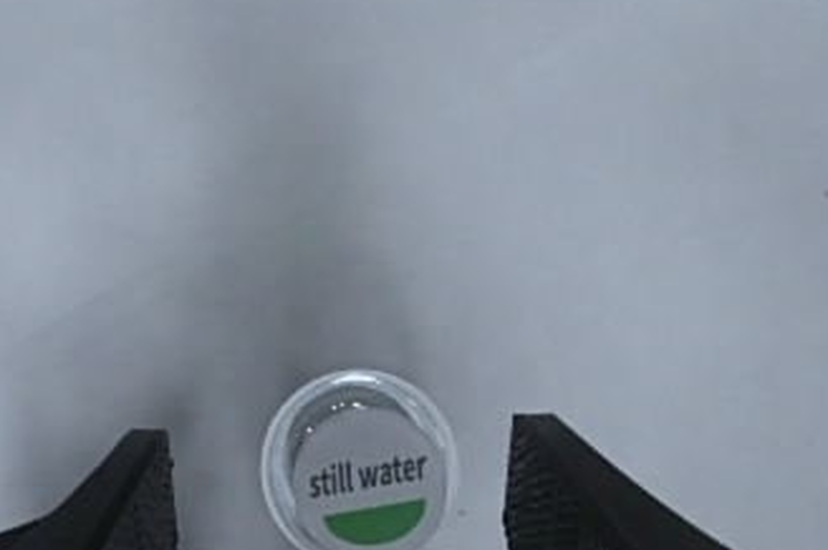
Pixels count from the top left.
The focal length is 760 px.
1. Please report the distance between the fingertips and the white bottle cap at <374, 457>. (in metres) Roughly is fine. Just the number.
0.03
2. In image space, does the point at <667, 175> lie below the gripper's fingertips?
no
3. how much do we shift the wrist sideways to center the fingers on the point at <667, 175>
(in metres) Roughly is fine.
right: 0.15
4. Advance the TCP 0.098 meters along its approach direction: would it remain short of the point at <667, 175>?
yes
